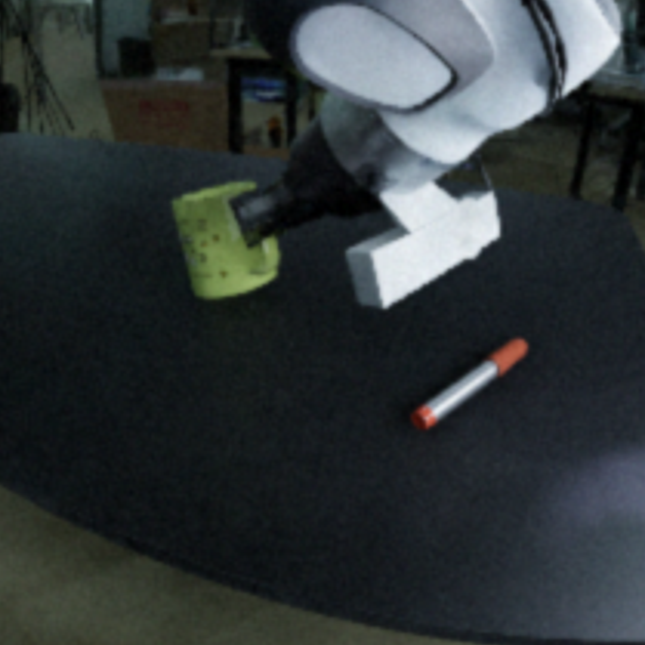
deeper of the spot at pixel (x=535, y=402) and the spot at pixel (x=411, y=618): the spot at pixel (x=535, y=402)
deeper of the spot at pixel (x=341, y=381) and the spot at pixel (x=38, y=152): the spot at pixel (x=38, y=152)
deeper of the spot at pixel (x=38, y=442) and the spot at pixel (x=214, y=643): the spot at pixel (x=214, y=643)
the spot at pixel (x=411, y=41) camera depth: 19.2 cm
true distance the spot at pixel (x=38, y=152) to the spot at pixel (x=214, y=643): 98.6 cm
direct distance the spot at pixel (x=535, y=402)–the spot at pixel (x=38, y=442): 39.8 cm
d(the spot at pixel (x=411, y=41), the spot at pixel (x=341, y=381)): 30.9 cm
